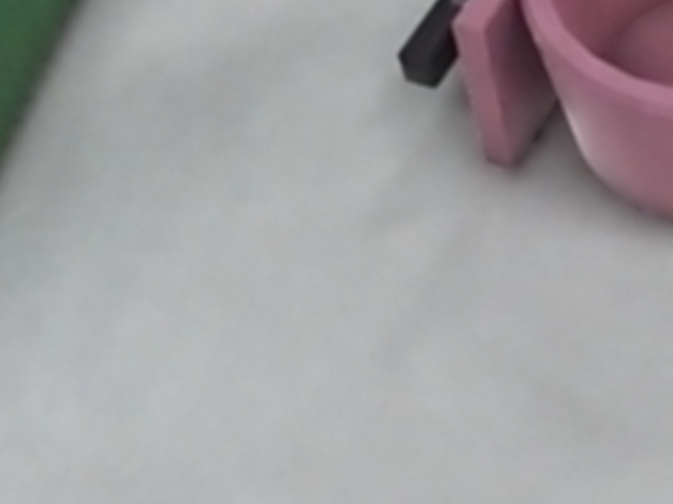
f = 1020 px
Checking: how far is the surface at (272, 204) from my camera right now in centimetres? 12.9 cm
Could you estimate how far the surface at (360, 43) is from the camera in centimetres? 14.1 cm
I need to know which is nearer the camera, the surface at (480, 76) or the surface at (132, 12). the surface at (480, 76)
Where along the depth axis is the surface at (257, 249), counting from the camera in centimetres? 12.5 cm
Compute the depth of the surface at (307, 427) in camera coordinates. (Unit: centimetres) 10.9 cm
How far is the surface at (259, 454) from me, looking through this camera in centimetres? 10.9 cm
